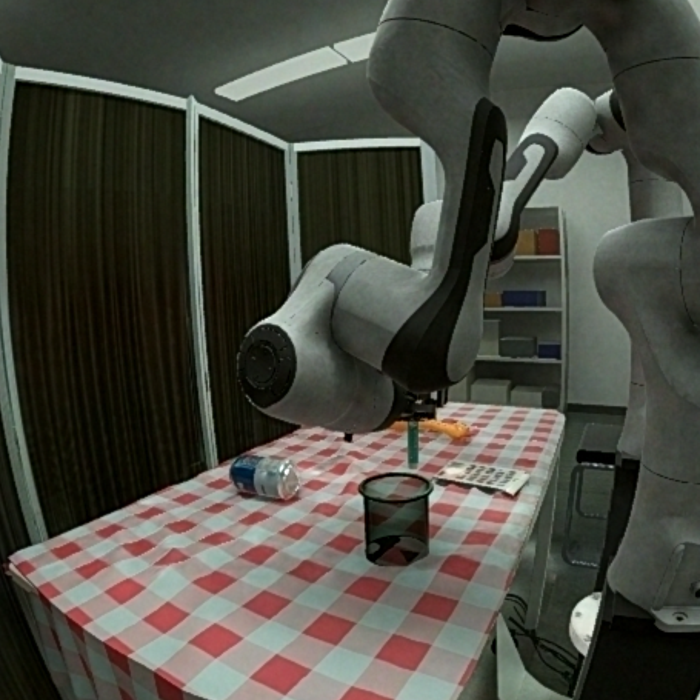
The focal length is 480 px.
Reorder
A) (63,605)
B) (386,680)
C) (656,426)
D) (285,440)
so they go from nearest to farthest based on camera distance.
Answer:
(386,680), (656,426), (63,605), (285,440)

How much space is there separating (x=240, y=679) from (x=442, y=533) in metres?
0.349

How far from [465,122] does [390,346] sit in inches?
7.53

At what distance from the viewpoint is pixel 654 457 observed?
39.1 centimetres

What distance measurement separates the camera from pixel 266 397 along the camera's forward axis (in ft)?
1.293

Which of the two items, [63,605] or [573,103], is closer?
[63,605]

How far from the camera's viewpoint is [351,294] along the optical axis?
407 mm

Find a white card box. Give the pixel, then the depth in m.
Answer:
(486, 477), 0.777 m

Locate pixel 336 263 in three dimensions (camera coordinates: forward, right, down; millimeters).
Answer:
(427, -12, -77)

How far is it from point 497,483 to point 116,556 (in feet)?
1.949

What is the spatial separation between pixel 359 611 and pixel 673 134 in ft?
1.771

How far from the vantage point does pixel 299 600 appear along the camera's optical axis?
467mm

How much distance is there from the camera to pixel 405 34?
34.5cm

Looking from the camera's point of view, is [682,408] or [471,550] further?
[471,550]

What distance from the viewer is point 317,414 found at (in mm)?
424

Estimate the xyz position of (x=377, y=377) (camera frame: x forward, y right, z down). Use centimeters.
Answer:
(49.5, 2.8, 2.8)

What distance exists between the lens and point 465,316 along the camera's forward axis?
0.375m

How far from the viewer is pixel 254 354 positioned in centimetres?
40.3

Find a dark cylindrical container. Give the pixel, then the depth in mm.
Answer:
(406, 510), 520 mm
